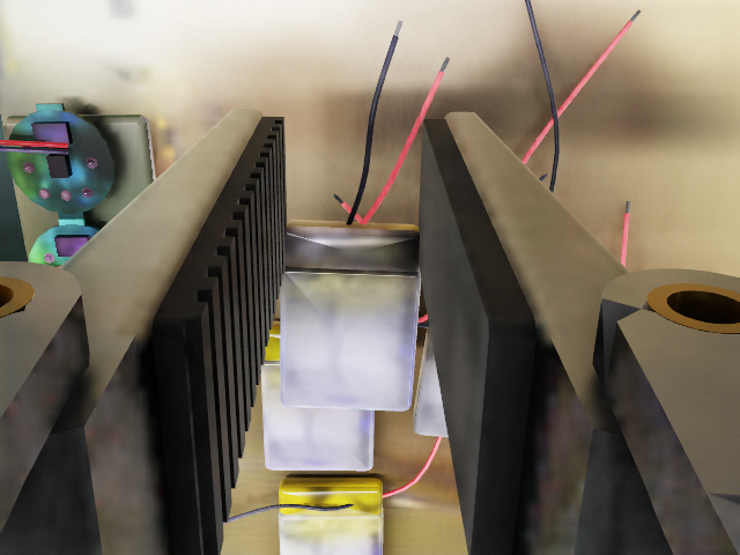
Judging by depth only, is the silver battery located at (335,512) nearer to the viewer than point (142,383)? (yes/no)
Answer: No.
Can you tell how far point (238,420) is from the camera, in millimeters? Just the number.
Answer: 70
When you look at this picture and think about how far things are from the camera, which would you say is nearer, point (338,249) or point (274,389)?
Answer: point (338,249)
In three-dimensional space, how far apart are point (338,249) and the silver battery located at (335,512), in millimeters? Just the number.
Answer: 63
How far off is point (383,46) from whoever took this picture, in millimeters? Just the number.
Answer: 123
